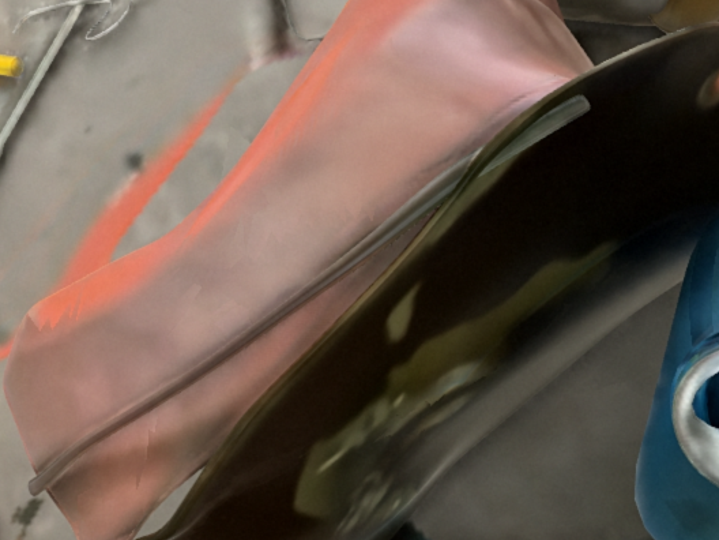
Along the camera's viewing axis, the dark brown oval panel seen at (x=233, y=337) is 319 millimetres out.
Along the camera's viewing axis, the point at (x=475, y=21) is 347 millimetres out.
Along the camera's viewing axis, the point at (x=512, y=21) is 353 millimetres out.
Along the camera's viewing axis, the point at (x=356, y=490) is 392 millimetres out.
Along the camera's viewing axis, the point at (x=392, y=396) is 346 millimetres out.
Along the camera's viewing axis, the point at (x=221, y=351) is 315 millimetres out.
